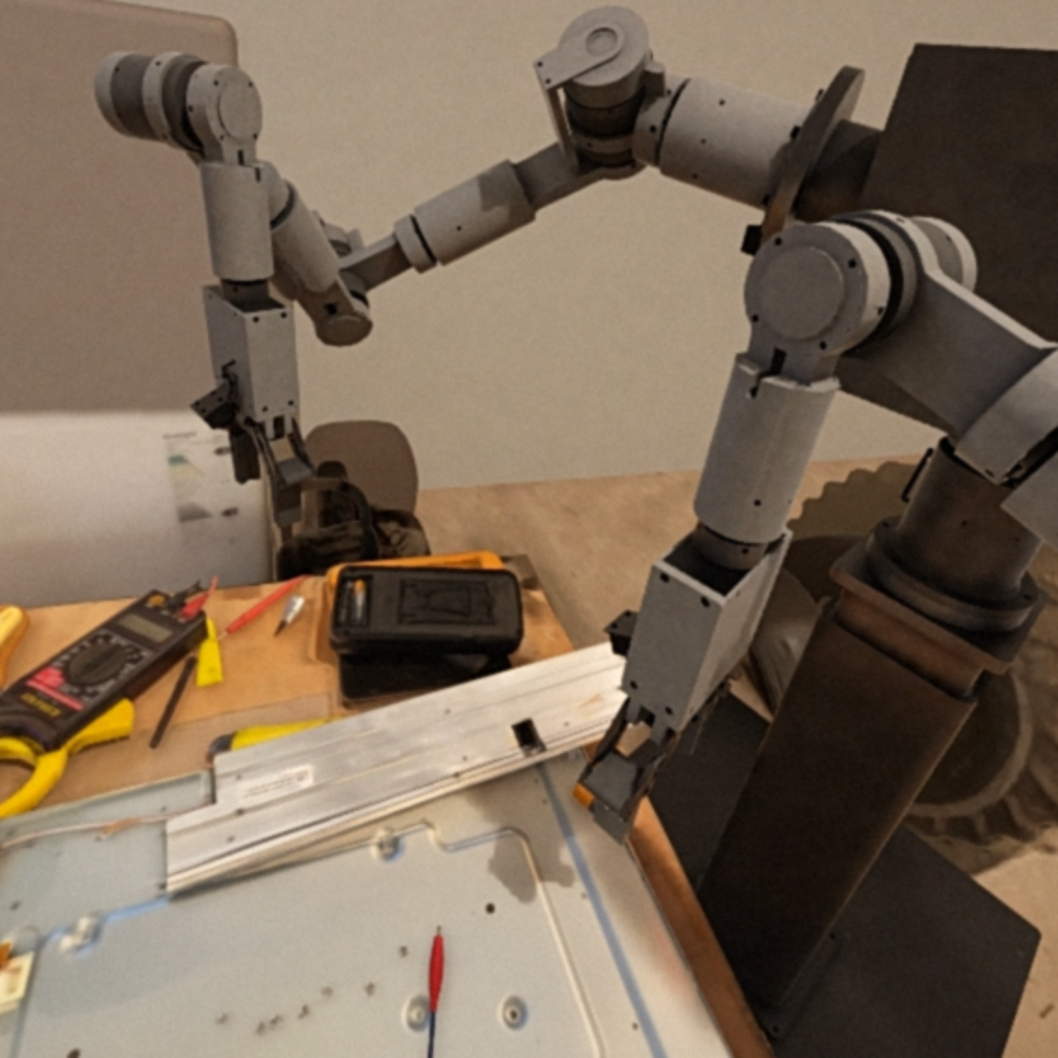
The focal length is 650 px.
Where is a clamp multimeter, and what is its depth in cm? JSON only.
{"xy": [15, 722], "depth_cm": 51.5}
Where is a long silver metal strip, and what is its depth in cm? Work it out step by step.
Pixel: (473, 724)
Endpoints: (373, 710), (408, 808)
Span in pixels = √((408 − 373)² + (808 − 710)²) = 104 px
Physical span ≈ 8.2 cm
Distance = focal length × physical span ÷ span in pixels = 650 × 8.2 ÷ 104 = 51.2 cm
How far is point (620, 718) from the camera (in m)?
0.380
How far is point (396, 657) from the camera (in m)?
0.647
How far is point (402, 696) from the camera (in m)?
0.613
